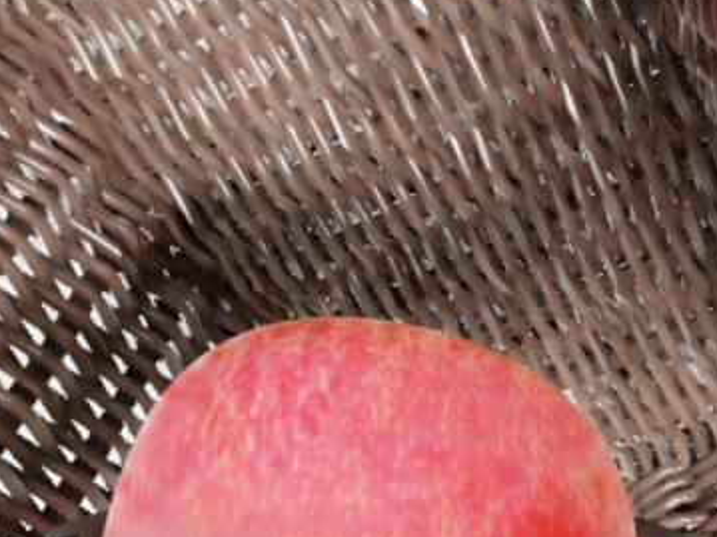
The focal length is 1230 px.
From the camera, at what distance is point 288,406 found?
16.1 cm

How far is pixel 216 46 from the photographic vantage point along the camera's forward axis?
0.253 metres

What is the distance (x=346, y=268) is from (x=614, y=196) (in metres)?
0.064

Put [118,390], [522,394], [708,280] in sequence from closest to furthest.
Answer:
[522,394], [118,390], [708,280]

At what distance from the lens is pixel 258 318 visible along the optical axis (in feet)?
1.003

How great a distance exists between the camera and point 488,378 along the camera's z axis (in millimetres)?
174

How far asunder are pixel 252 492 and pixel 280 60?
4.89 inches

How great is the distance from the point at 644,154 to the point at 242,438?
14.2 cm

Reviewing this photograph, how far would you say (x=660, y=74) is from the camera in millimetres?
257

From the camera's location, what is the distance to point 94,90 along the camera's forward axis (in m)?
0.265

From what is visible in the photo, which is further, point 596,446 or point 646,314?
point 646,314

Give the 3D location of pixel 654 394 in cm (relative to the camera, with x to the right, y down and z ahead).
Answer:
(7.6, 3.2, 31.8)

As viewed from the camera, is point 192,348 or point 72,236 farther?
point 192,348

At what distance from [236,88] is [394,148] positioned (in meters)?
0.044

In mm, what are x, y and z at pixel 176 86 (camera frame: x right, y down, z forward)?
(-39, -39, 263)

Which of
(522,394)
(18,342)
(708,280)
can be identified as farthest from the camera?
(708,280)

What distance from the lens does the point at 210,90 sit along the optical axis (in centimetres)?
26.1

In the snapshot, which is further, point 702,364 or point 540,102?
point 702,364

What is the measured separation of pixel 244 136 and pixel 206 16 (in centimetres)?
2.9

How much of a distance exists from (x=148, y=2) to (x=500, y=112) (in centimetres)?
7.6

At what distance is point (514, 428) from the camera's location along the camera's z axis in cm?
16.7

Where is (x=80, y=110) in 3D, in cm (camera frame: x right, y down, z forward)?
(-6.0, -3.4, 26.7)

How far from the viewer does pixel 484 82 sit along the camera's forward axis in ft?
0.834
